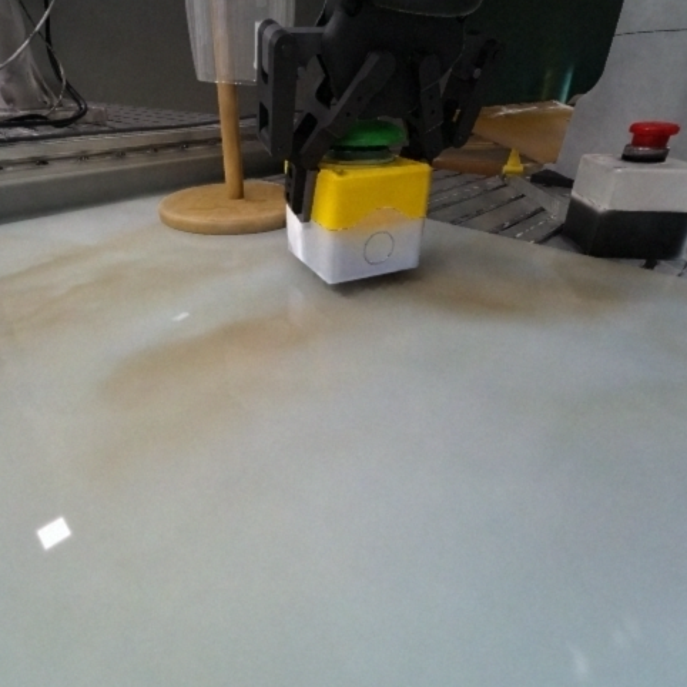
> The red emergency stop button at pixel (624,208) — depth in centimeters?
The red emergency stop button at pixel (624,208) sits 34.1 cm from the camera.
> Give the depth of point (71,324) relative to the camera. Report lengths in centimeters.
The depth at point (71,324) is 24.2 cm.
> How far do you reckon the red emergency stop button at pixel (624,208) is from the green button box at pixel (371,235) in centimeters?
The red emergency stop button at pixel (624,208) and the green button box at pixel (371,235) sit about 21.0 cm from each other.
> Estimate the distance from the camera to point (384,428). Report lengths in centimeters.
The depth at point (384,428) is 18.4 cm.
> How far into the scene is the green button box at pixel (371,235), counting from the camera in centimeters?
The picture puts the green button box at pixel (371,235) at a depth of 26.6 cm.
